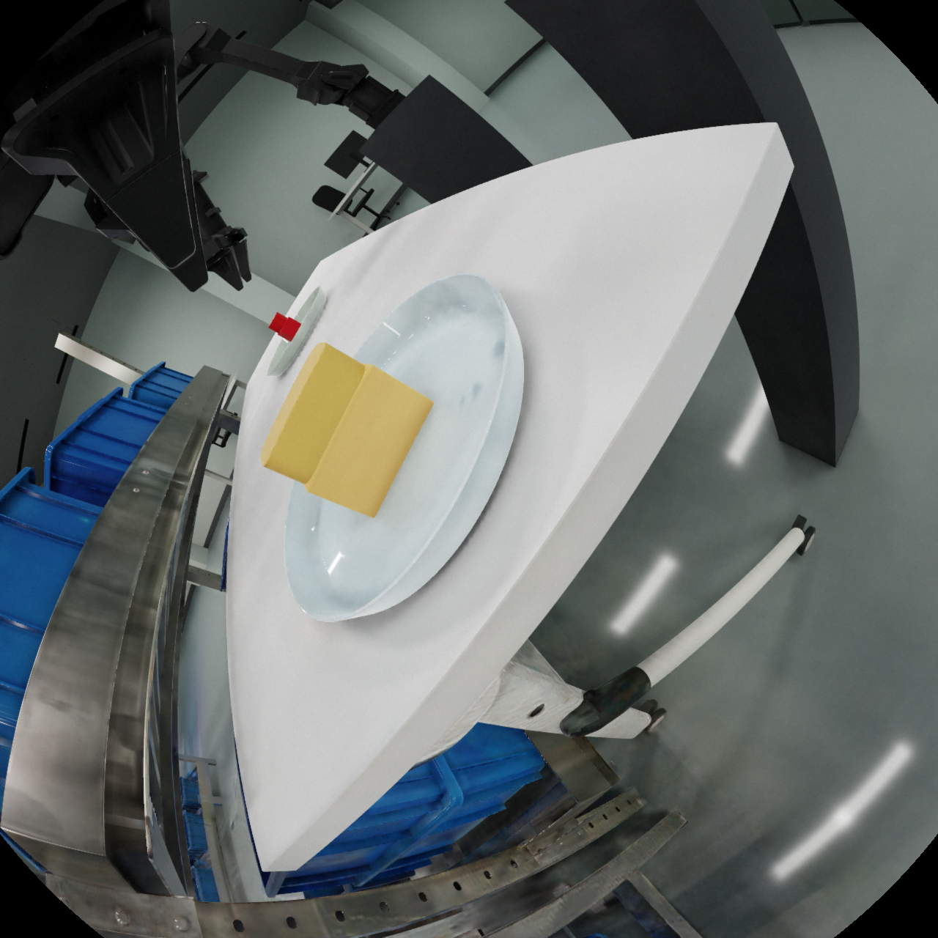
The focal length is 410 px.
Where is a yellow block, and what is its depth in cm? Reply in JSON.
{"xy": [371, 425], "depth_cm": 17.6}
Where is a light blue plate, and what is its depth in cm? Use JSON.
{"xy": [475, 390], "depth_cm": 16.8}
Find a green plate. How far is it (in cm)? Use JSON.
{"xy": [275, 370], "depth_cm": 61.0}
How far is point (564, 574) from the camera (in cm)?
12.9
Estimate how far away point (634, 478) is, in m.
0.126
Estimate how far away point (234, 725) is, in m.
0.252
